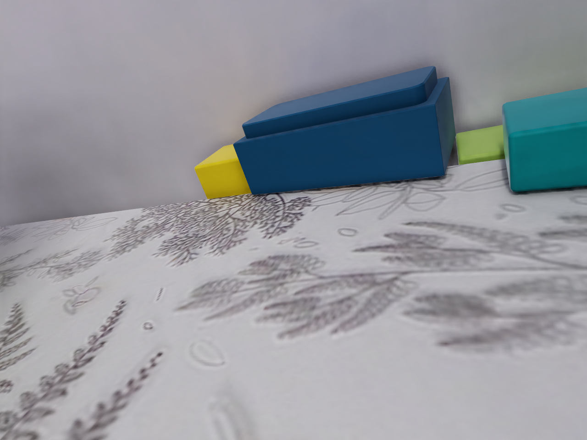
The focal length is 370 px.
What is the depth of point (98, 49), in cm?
15.8
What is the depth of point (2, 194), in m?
0.24
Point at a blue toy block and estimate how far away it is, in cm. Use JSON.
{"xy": [404, 126], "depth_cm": 9.4}
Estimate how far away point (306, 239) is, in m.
0.09
